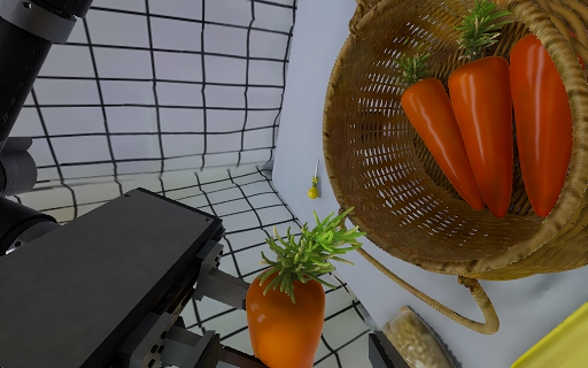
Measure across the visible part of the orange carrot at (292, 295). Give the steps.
Actual size ≈ 8.6 cm
Edges: (266, 364), (321, 222)
Apparent size = √((321 − 266)² + (364 − 222)²) = 152 px
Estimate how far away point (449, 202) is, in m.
0.30
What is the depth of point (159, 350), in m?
0.14
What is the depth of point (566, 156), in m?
0.20
